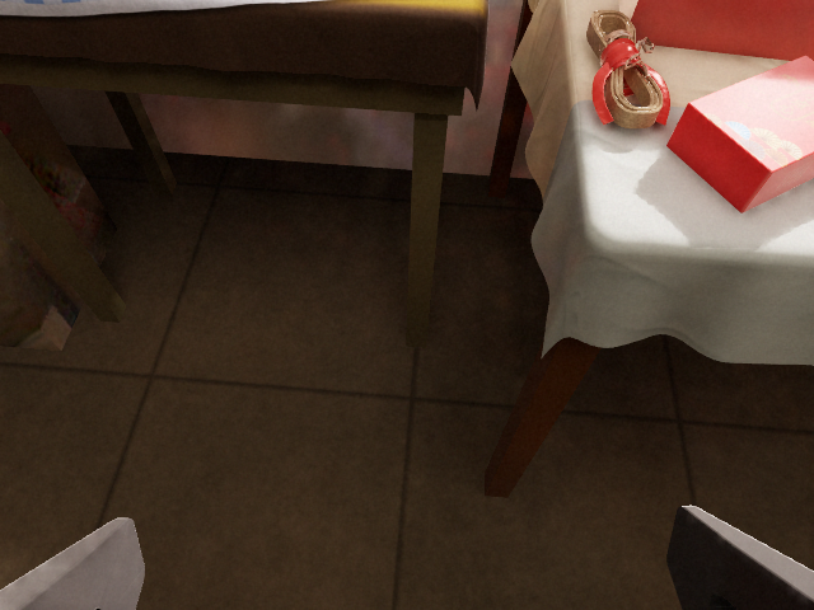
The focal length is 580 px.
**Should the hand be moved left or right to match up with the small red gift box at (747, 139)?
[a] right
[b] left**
a

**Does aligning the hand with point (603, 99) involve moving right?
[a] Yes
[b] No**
a

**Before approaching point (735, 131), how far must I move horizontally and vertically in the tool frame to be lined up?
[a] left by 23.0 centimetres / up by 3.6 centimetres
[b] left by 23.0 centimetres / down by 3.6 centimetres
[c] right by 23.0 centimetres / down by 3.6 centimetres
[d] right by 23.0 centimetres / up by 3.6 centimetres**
d

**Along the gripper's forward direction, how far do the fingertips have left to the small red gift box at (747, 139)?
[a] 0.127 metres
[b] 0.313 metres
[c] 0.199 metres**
b

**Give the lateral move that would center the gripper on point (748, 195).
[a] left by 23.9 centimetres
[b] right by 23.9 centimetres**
b

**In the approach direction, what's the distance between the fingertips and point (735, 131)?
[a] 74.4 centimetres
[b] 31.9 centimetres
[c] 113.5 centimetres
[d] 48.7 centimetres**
b

